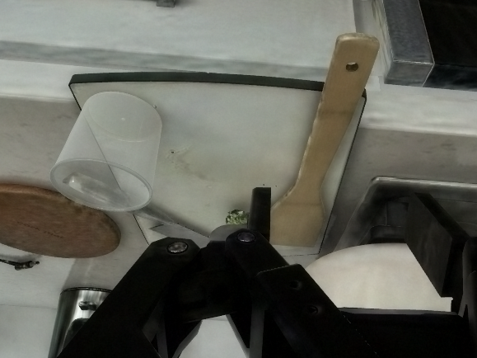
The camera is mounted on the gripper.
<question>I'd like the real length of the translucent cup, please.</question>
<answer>89 millimeters</answer>
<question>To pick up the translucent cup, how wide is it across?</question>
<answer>63 millimeters</answer>
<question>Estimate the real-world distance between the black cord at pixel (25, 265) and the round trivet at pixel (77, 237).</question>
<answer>167 millimeters</answer>
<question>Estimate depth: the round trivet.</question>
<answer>529 millimeters</answer>
